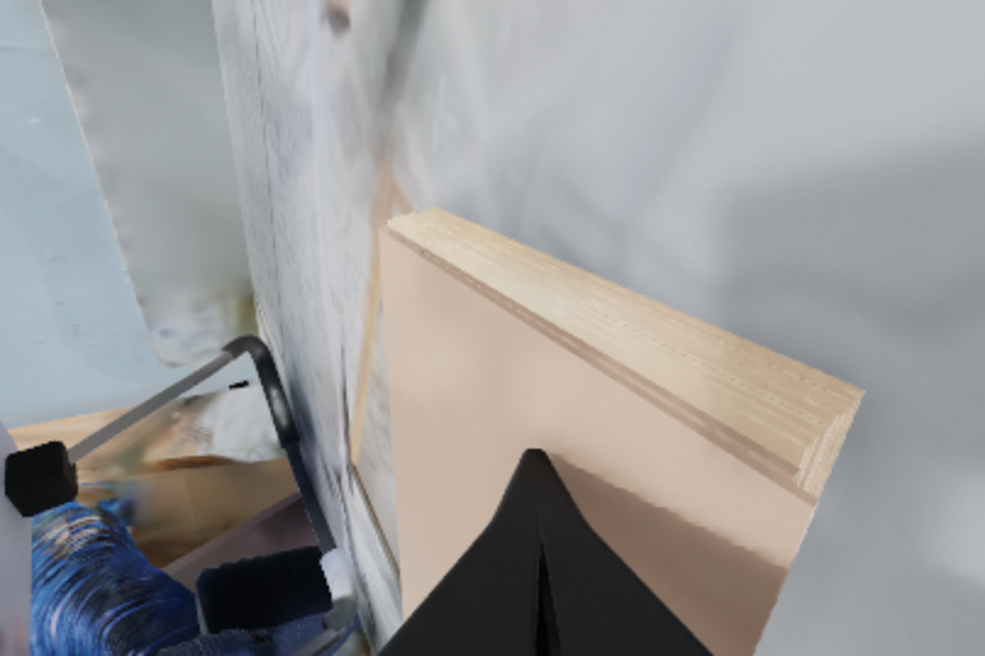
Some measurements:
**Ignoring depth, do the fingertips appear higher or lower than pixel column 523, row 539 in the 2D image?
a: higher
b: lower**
a

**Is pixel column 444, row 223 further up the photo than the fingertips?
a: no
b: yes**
b

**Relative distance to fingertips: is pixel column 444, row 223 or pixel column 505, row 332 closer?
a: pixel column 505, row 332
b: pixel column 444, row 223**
a

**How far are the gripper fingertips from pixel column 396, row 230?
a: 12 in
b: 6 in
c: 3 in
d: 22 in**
c

